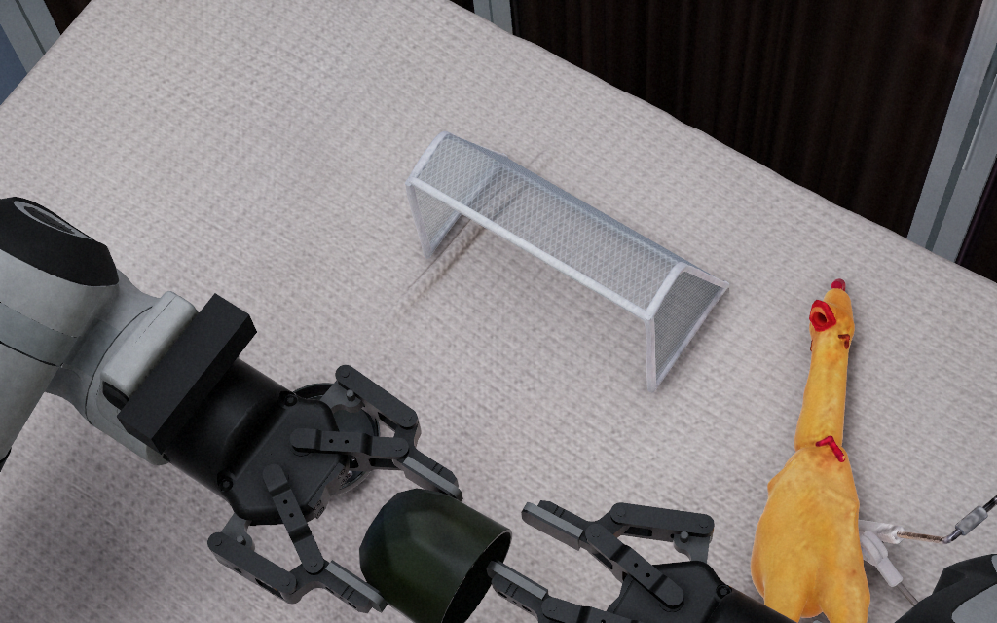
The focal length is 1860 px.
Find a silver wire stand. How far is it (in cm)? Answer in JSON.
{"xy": [894, 532], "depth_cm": 120.4}
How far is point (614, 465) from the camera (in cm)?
130.2
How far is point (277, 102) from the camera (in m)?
1.441
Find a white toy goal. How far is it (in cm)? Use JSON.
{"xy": [668, 300], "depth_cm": 124.7}
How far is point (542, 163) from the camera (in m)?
1.402
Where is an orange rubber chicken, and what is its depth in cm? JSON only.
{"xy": [794, 579], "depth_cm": 119.2}
